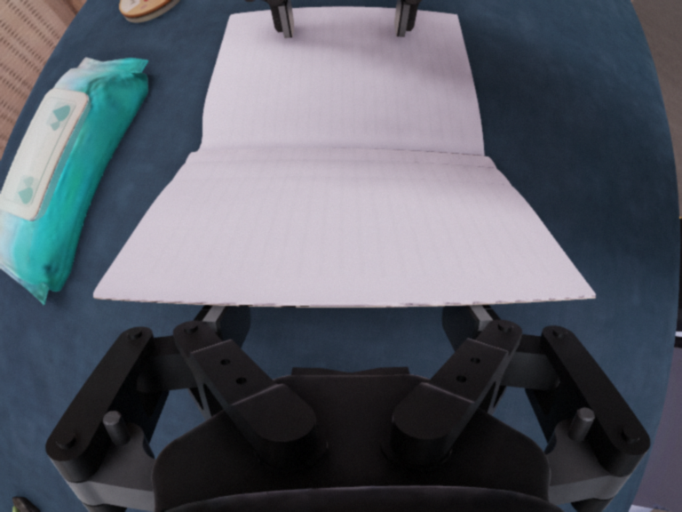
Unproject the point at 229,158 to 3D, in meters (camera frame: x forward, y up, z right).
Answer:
(0.220, 0.064, -0.074)

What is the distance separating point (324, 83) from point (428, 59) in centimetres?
8.9

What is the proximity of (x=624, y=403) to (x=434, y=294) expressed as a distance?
75mm

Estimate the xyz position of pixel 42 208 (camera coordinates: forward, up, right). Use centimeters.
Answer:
(19.0, 3.4, -21.6)

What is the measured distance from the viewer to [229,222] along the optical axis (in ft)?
0.53

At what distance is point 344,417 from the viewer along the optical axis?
2.83 inches

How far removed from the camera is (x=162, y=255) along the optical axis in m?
0.14

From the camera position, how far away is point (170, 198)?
0.18m

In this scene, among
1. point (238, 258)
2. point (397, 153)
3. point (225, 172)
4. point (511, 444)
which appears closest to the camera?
point (511, 444)

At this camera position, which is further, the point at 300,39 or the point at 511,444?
the point at 300,39

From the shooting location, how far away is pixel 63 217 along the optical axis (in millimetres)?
211

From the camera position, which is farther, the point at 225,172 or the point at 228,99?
the point at 228,99

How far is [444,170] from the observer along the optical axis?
210 millimetres

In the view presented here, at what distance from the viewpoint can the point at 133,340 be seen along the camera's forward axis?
9.5cm

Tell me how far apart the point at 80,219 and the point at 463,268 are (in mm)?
274

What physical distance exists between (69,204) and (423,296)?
26.0cm

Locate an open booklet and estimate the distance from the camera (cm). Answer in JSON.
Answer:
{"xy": [359, 220], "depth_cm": 16.3}

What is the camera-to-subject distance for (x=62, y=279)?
22.0 centimetres
